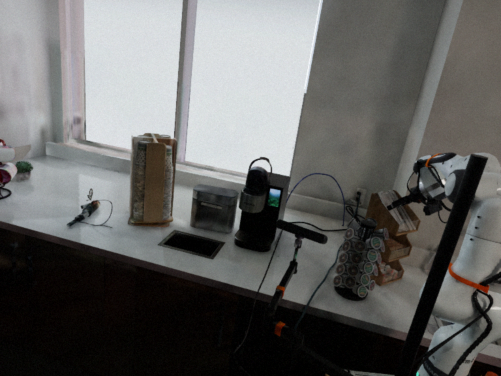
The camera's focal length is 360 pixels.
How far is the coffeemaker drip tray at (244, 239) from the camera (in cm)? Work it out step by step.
Physical size ≈ 19.8 cm
Opposite edges: (234, 237), (271, 246)
Apparent size = √((271 - 234)² + (246 - 237)²) = 38 px
Depth = focal length · physical size / apparent size = 360 · 19.8 / 38 = 187.6 cm
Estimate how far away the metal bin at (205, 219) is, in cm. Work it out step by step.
Physical size ≈ 24.3 cm
Opposite edges: (191, 205), (236, 211)
Apparent size = √((236 - 191)² + (211 - 205)²) = 45 px
Depth = focal length · physical size / apparent size = 360 · 24.3 / 45 = 194.4 cm
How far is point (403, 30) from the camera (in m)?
2.023
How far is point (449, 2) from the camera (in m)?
1.820
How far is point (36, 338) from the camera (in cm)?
198.4
